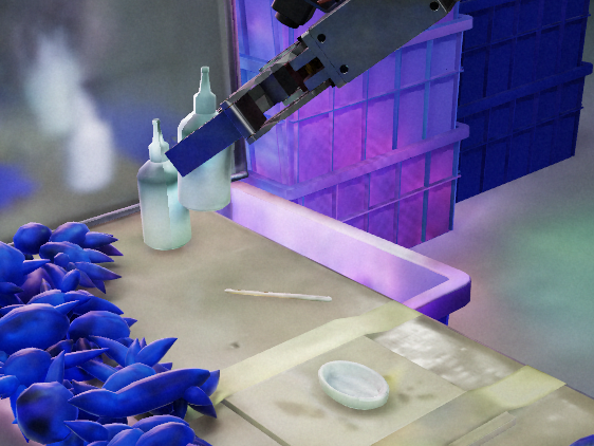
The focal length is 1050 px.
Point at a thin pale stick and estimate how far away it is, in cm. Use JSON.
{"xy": [238, 292], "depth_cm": 72.7}
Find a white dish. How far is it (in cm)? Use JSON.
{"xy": [355, 376], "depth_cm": 60.8}
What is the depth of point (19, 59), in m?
0.77
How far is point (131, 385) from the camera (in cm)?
55.3
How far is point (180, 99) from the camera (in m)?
0.86
